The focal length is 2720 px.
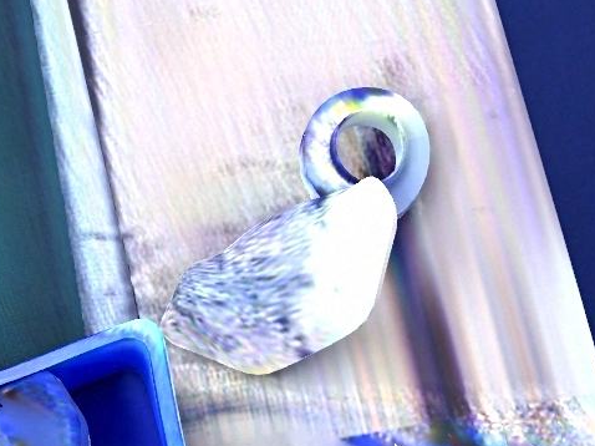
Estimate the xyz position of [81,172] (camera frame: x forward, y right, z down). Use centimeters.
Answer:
(269.8, -21.4, -5.0)

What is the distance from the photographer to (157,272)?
2.656 metres

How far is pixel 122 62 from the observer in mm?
2733

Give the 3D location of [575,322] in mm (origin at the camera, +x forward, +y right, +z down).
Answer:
(2639, 269, 96)

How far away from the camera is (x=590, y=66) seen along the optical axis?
141.86 inches

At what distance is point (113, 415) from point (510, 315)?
398 millimetres

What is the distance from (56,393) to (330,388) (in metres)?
0.294

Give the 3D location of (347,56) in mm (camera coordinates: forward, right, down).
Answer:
(2735, 51, -167)

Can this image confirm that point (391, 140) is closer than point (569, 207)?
Yes

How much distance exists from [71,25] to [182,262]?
0.918ft

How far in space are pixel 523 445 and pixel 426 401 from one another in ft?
0.332

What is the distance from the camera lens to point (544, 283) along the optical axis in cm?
265.3

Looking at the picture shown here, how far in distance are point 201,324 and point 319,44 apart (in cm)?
32.7

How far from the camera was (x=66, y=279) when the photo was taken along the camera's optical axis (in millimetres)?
2676

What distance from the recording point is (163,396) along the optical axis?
244.3cm

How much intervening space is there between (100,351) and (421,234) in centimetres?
37.2

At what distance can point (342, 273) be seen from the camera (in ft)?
8.441

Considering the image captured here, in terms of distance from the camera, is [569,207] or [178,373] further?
[569,207]

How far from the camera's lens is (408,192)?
2.643 m

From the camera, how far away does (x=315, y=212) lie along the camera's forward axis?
2.615 metres
